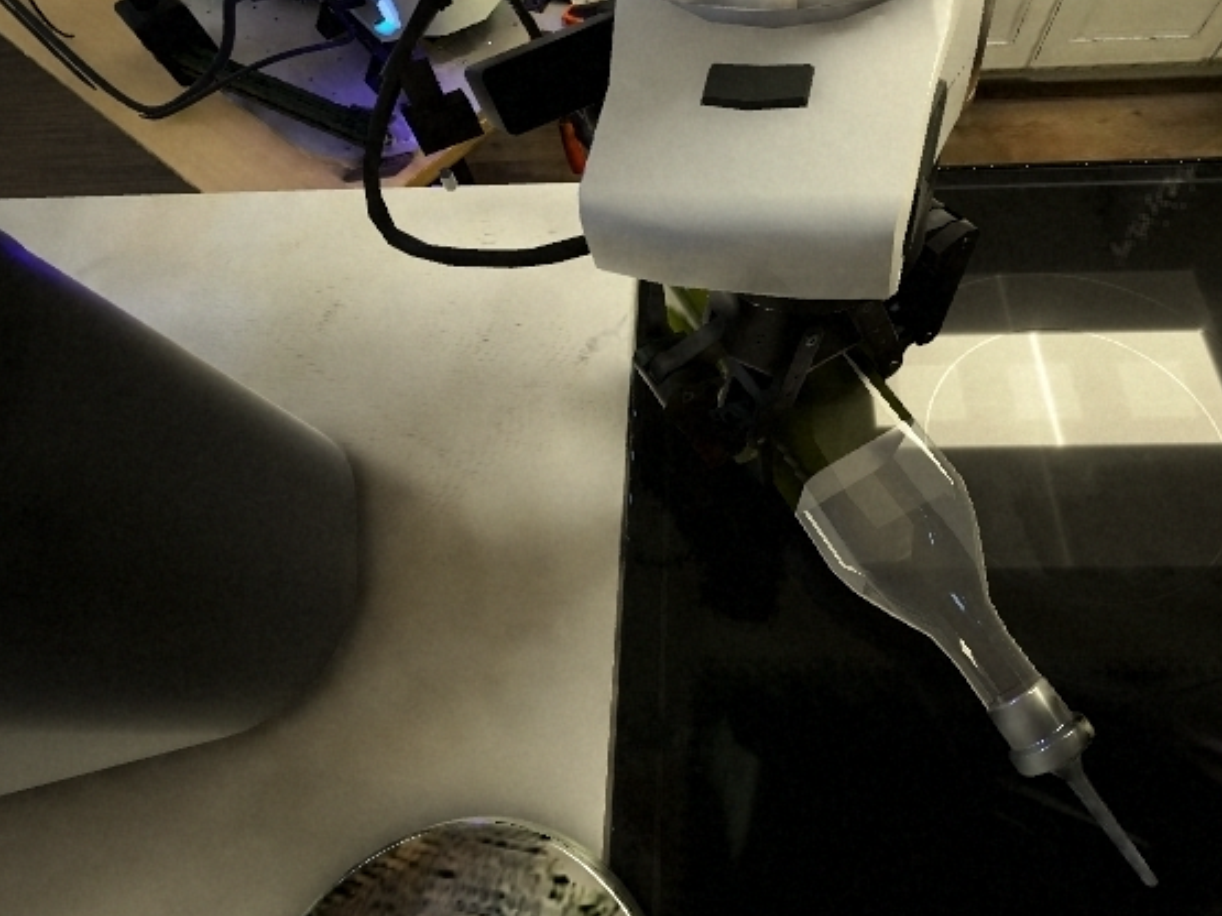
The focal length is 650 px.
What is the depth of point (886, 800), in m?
0.271
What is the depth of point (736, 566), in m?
0.316
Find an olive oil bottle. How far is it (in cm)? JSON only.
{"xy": [930, 551], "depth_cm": 24.9}
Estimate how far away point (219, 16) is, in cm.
77.1
